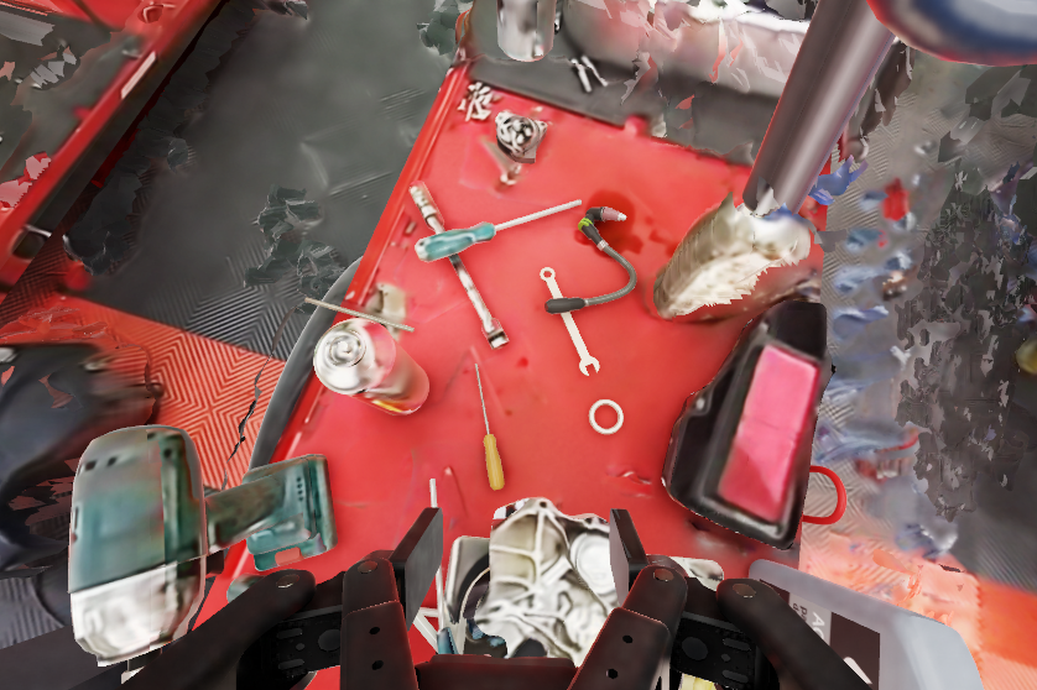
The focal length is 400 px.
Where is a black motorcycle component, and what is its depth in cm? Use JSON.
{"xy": [735, 474], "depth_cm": 42.2}
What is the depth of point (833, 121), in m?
0.259
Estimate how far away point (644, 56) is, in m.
0.567
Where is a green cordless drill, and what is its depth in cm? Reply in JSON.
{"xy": [157, 497], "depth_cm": 23.4}
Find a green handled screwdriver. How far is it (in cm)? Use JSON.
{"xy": [423, 251], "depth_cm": 46.1}
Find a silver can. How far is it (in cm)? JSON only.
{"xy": [364, 356], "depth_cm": 31.1}
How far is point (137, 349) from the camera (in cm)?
97.9
